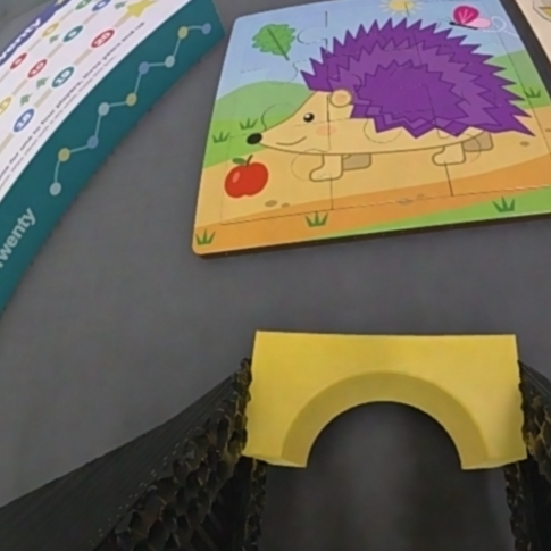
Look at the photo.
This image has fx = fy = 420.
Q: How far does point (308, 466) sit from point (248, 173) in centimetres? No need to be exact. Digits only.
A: 10
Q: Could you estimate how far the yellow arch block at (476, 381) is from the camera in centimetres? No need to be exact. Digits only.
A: 8
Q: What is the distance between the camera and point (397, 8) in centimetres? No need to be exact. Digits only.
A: 17
